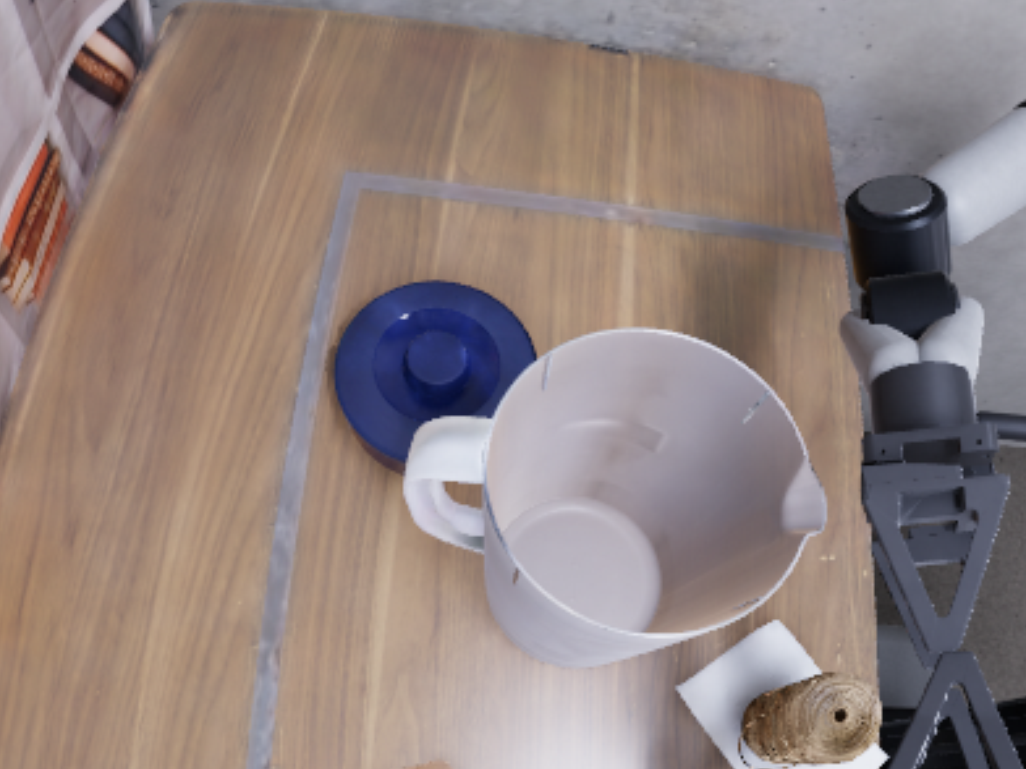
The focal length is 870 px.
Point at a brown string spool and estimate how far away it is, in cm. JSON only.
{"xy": [773, 731], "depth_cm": 53.4}
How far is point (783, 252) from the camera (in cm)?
82.8
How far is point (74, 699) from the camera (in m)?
0.521
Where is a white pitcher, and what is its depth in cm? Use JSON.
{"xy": [658, 445], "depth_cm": 56.0}
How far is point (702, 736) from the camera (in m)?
0.597
